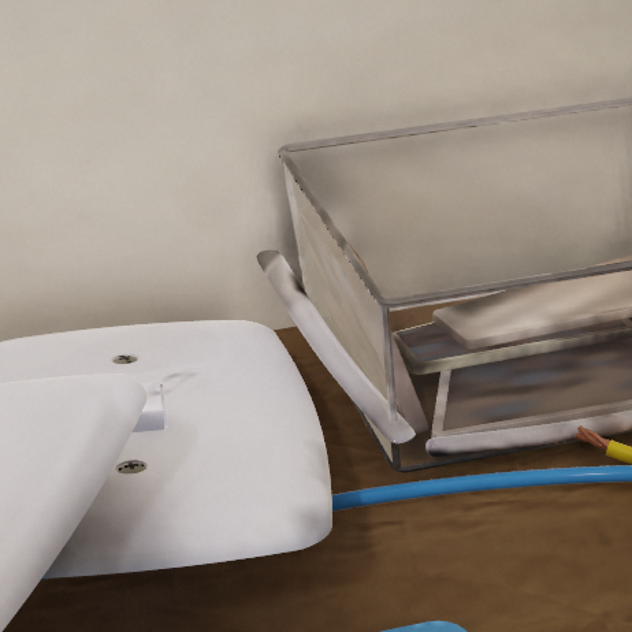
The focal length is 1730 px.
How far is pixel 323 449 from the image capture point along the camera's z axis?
14.62 inches

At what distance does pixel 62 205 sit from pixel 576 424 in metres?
0.142

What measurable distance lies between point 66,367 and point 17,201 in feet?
0.175

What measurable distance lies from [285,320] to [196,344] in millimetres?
65

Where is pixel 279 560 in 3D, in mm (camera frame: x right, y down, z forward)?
(-8, 55, 388)

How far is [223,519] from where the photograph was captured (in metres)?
0.336

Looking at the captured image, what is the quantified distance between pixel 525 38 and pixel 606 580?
6.09 inches

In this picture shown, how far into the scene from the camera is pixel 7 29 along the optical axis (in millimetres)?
418

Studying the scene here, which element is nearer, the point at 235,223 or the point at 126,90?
the point at 126,90

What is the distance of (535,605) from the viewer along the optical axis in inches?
14.73

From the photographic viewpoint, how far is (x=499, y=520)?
400 millimetres

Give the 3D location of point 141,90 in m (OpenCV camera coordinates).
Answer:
(-0.044, -0.057, 0.436)

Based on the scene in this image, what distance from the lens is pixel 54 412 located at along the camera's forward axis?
13.00 inches

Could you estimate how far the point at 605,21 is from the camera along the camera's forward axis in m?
0.467

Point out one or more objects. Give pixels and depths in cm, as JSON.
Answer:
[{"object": "blue wire", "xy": [534, 480], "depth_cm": 40.7}, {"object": "clear box", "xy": [448, 229], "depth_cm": 47.5}]

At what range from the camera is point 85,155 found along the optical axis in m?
0.440
